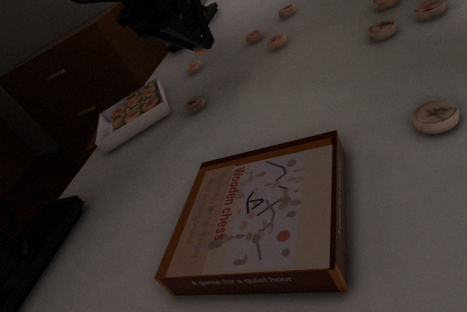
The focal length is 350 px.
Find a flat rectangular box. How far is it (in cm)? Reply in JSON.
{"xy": [267, 203], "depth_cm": 22.8}
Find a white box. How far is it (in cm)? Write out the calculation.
Position in the image: (108, 132)
Opposite edges: (95, 138), (164, 94)
Span in pixels = √((164 - 95)² + (138 - 94)²) = 82 px
True span ≈ 11.8 cm
Distance from the camera = focal length · true span / span in pixels = 350 · 11.8 / 82 = 50.4 cm
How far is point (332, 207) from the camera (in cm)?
19.9
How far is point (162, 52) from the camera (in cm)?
213.0
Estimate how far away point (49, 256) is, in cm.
34.8
